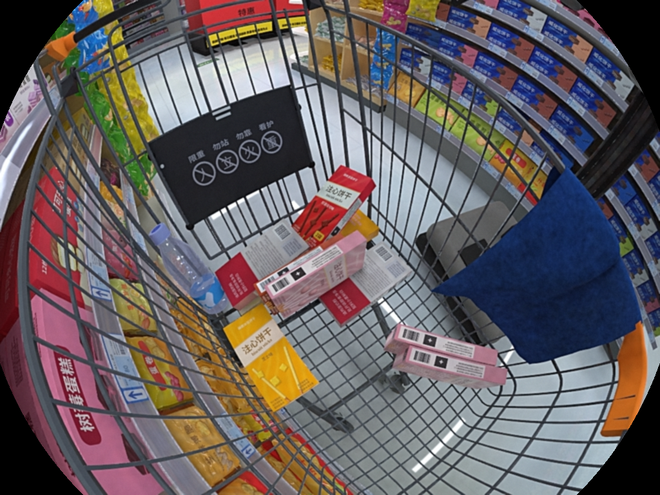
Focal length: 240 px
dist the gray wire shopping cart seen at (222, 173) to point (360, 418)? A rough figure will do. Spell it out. thirty-one inches
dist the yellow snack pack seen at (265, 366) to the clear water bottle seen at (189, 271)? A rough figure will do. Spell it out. seven inches
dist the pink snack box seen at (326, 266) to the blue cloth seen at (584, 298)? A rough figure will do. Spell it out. twelve inches
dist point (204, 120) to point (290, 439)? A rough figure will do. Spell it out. eighteen inches
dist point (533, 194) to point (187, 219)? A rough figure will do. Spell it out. seventeen inches
